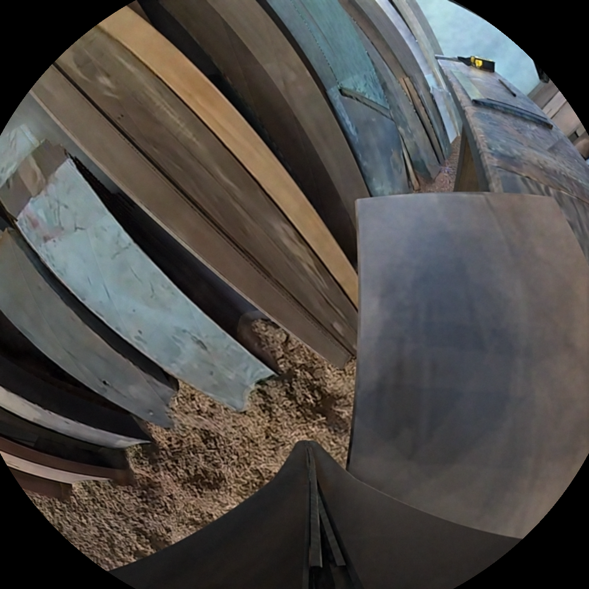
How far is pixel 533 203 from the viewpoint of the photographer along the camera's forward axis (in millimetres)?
63

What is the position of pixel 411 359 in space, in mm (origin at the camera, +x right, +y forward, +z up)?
(35, 62, -19)

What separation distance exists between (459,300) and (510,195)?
72 mm

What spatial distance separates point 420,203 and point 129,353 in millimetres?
494

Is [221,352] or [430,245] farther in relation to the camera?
[221,352]

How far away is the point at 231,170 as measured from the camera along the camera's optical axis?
0.776ft

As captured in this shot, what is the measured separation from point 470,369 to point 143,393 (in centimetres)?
52.4

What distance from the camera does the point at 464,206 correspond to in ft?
0.250

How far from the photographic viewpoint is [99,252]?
24.6 centimetres

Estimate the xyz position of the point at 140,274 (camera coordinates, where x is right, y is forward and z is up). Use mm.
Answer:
(-235, 296, 30)

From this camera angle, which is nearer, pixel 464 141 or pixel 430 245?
pixel 430 245

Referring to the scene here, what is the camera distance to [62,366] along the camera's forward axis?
0.253 meters

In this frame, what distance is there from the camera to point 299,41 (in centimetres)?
35.5

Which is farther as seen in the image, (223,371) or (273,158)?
(223,371)

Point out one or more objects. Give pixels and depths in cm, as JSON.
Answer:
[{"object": "wooden plank", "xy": [209, 248], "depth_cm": 26.0}, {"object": "pale blue plank", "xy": [102, 249], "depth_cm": 24.9}, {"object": "blue grey leaning slab", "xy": [383, 145], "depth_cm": 61.8}, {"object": "leaning brown plank", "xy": [268, 210], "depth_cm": 28.2}]

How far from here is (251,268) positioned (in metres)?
0.303

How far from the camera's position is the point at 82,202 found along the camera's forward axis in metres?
0.209

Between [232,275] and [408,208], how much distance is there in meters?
0.241
